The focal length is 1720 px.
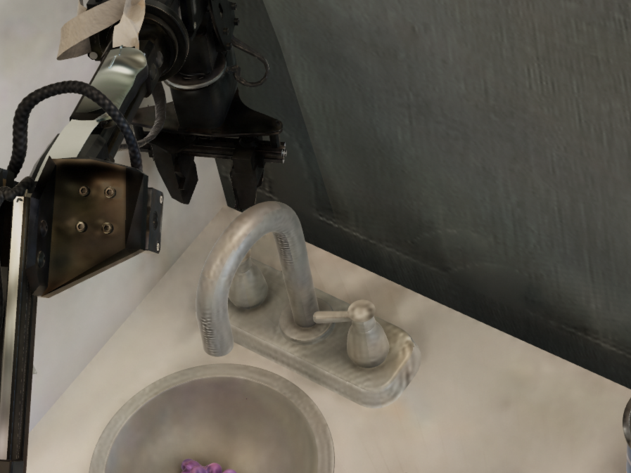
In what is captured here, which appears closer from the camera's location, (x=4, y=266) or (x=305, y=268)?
(x=4, y=266)

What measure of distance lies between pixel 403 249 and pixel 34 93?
1.815ft

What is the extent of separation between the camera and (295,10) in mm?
1112

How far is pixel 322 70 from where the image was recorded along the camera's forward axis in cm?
115.0

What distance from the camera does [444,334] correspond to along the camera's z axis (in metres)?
1.166

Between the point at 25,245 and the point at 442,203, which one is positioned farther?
the point at 442,203

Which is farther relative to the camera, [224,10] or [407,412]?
[407,412]

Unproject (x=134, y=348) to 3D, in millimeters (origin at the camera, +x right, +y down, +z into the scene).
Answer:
(-125, 77, 1191)

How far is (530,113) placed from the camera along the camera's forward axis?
104.7 centimetres

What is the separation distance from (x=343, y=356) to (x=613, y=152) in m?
0.237

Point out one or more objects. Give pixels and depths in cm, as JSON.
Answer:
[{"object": "spout", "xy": [244, 230], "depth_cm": 103.4}, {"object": "tap handle", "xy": [374, 344], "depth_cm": 112.1}]

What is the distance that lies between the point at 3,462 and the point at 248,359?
0.460 meters

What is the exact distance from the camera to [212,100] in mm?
1051

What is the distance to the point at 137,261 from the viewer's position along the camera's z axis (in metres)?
1.190

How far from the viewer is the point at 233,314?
3.869ft

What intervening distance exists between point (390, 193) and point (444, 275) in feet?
0.287

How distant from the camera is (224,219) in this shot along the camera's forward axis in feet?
4.112

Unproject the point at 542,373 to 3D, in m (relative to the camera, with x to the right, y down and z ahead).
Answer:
(0.150, 0.091, 1.136)
